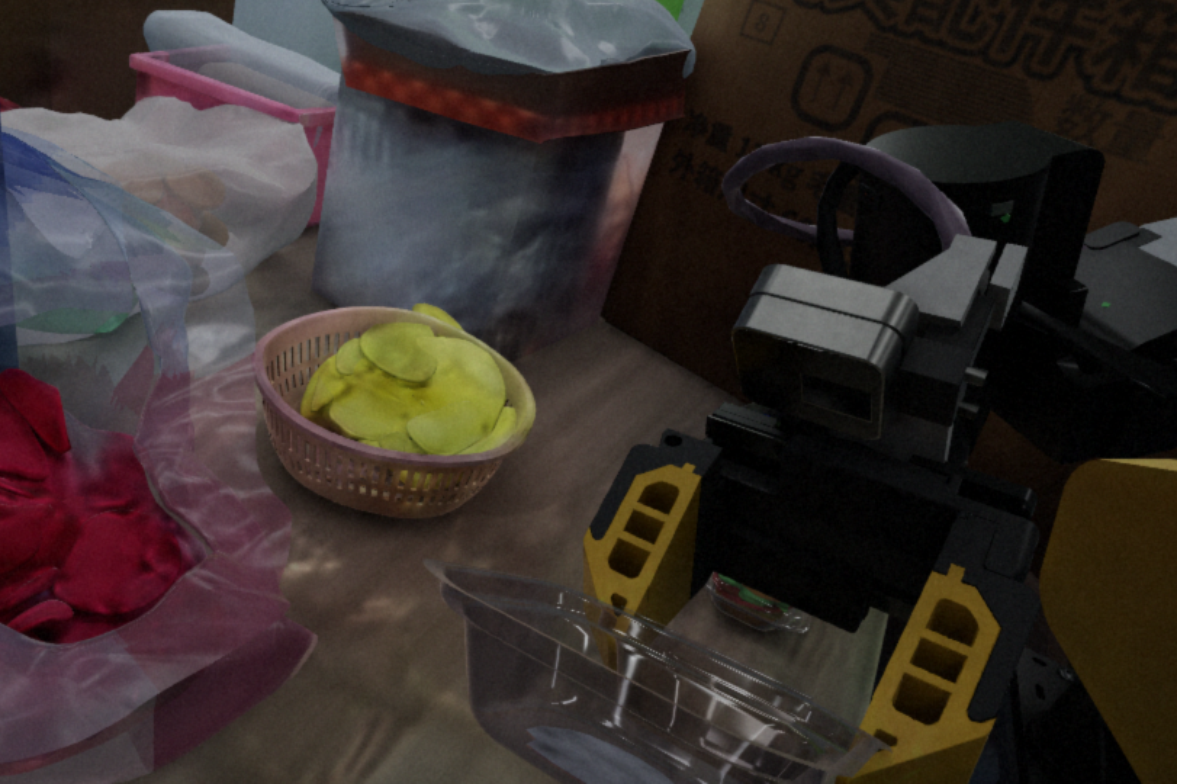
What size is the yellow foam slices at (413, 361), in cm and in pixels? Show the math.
Real size ≈ 11.3 cm
Opposite edges: (360, 341), (491, 391)
Apparent size = √((491 - 360)² + (391 - 341)²) = 140 px
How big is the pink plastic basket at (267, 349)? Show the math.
Real size ≈ 19.2 cm
Opposite edges: (264, 412), (535, 412)
Apparent size = 535 - 264 = 271 px
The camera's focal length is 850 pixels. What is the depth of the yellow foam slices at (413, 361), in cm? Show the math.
Depth = focal length · real size / apparent size = 850 · 11.3 / 140 = 68.6 cm
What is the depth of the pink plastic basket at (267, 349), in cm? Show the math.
Depth = focal length · real size / apparent size = 850 · 19.2 / 271 = 60.2 cm
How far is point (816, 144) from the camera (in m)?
0.284
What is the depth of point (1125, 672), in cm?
6.3
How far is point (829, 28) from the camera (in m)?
0.765
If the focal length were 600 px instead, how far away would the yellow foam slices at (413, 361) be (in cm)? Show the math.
Depth = focal length · real size / apparent size = 600 · 11.3 / 140 = 48.4 cm
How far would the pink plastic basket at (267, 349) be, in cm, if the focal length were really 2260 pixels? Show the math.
Depth = focal length · real size / apparent size = 2260 · 19.2 / 271 = 160.1 cm
